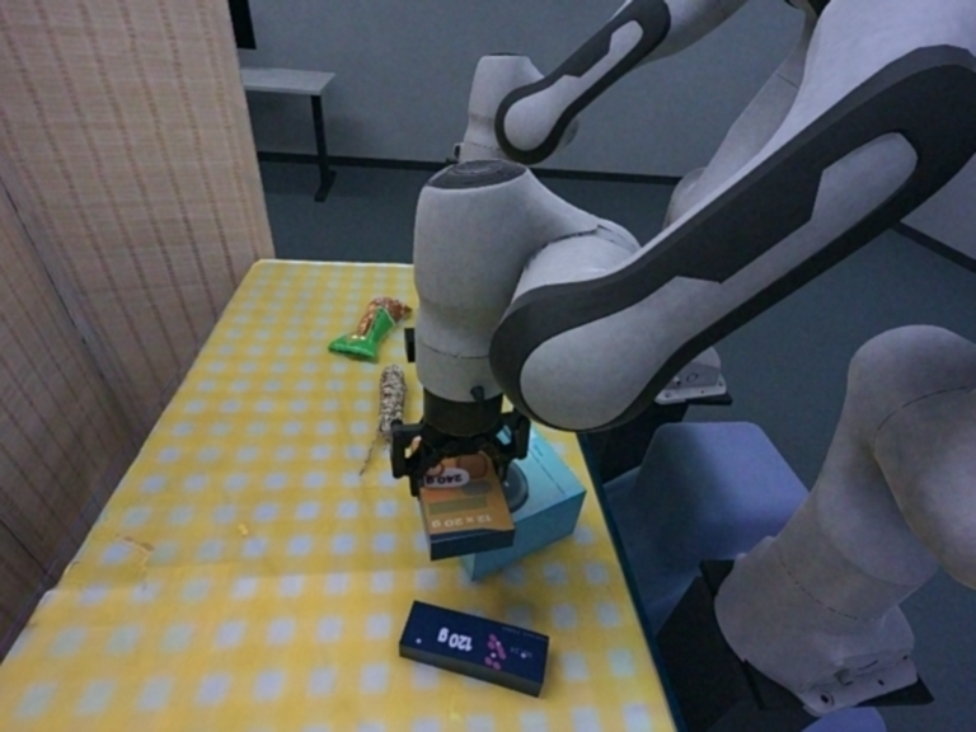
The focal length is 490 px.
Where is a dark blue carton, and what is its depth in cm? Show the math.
Pixel: (431, 637)
Opposite edges: (405, 625), (544, 667)
Apparent size = √((544 - 405)² + (667 - 625)²) = 145 px
Physical size ≈ 15.6 cm
Distance from the camera = focal length · physical size / apparent size = 490 · 15.6 / 145 = 52.7 cm
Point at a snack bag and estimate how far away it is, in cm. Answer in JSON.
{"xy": [393, 311], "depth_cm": 103.7}
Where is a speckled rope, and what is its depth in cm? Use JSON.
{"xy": [389, 412], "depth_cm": 78.9}
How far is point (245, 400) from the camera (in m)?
0.840
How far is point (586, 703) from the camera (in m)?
0.523
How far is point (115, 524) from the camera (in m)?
0.639
